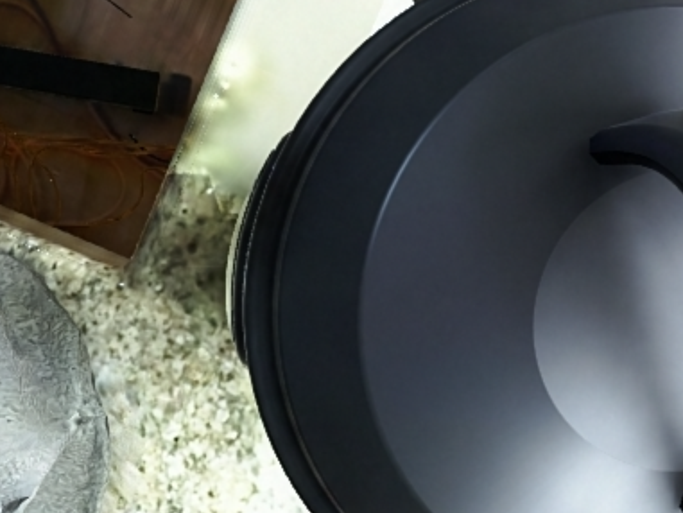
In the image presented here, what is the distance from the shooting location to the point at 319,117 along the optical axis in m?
0.244

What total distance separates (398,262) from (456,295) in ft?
0.070

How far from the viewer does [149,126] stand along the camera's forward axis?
1245mm

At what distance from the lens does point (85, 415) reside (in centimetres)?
38.5

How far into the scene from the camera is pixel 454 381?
21.3cm

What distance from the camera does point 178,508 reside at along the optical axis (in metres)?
0.429

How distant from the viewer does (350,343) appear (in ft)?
0.700

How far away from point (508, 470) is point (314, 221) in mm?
108

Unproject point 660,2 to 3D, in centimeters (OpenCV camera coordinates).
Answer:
(10.2, -8.3, 23.5)

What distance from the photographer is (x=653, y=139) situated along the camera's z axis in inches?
7.68

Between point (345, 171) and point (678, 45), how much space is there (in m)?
0.114

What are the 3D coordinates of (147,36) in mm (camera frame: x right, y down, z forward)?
(-404, -447, 1246)

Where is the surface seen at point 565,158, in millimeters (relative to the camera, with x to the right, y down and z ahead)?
(69, -30, 219)

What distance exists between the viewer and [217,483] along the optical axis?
1.430ft

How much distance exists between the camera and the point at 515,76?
221mm
